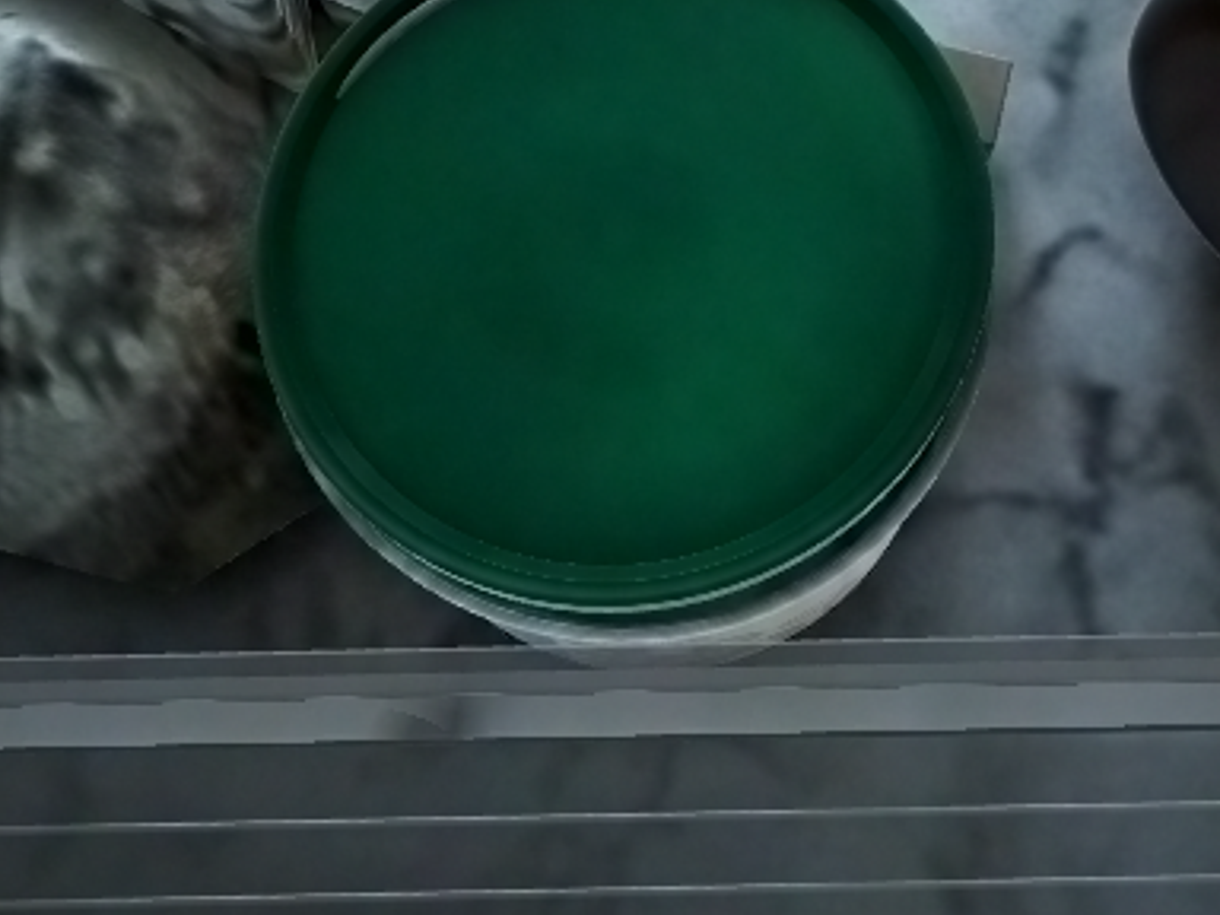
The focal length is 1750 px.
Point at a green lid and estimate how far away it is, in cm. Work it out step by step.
Position in the image: (592, 211)
Edges: (251, 257), (994, 257)
Size in the image = 994 - 251 = 743 px
Physical size ≈ 8.5 cm
Depth = focal length · physical size / size in the image = 1750 · 8.5 / 743 = 20.0 cm
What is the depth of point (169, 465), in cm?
23.1
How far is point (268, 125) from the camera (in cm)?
23.2
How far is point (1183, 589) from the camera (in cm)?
25.8
